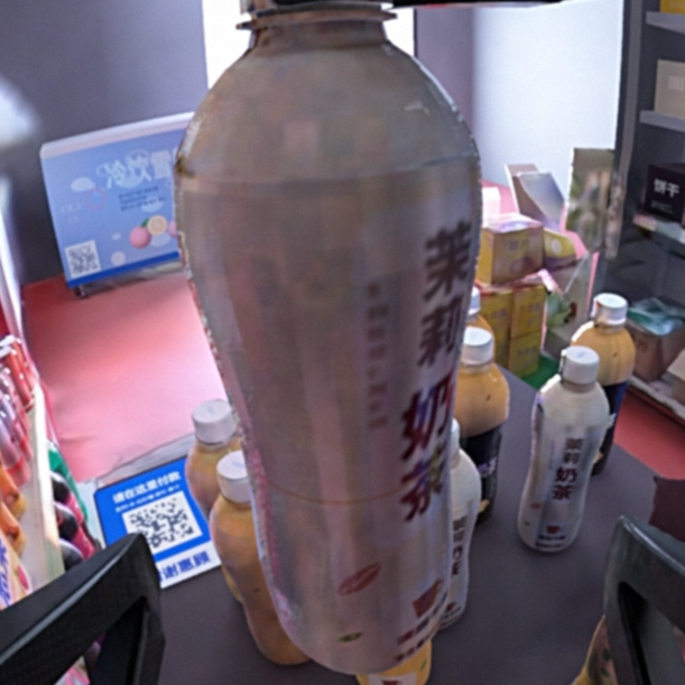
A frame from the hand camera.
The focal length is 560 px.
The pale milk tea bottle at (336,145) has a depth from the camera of 88 mm.
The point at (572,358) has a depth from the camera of 418 mm.
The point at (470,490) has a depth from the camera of 364 mm.
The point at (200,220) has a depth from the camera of 100 mm.
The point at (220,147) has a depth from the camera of 94 mm.
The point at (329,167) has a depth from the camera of 88 mm.
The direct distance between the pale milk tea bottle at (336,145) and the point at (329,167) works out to 4 mm.
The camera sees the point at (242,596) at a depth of 384 mm.
